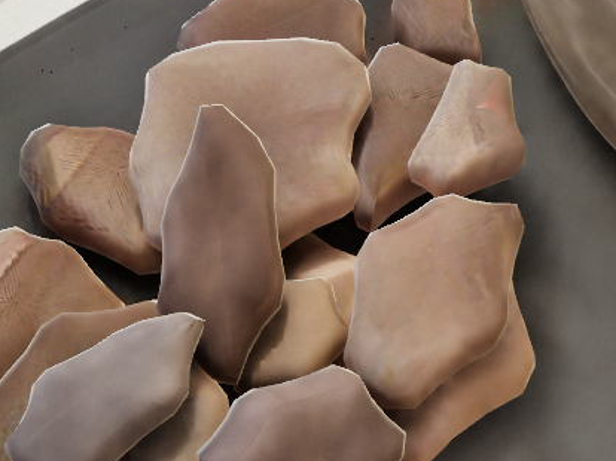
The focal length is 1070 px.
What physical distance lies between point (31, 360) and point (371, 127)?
0.075 meters

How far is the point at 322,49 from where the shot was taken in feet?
0.640

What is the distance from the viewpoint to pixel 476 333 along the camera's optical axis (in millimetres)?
164

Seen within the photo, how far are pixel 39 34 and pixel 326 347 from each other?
0.105m

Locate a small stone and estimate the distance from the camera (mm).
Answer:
[140, 366], 148 mm

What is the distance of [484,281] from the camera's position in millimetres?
167

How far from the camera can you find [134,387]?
0.147 m

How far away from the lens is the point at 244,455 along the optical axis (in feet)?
0.478

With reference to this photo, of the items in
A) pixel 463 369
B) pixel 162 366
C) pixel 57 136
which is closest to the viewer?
pixel 162 366

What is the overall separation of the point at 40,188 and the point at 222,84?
0.038m

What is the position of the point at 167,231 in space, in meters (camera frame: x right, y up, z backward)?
(-0.021, 0.000, -0.161)

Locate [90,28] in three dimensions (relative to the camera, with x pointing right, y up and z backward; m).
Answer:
(-0.047, 0.043, -0.228)

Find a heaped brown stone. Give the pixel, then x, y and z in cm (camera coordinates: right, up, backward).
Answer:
(412,321), at (1.6, -1.4, -16.3)

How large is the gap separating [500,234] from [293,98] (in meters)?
0.044

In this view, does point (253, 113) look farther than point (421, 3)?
No

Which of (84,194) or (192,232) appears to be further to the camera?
(84,194)

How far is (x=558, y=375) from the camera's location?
190 mm

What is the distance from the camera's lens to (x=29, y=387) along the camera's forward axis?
160 mm

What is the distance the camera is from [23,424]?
14.8 cm
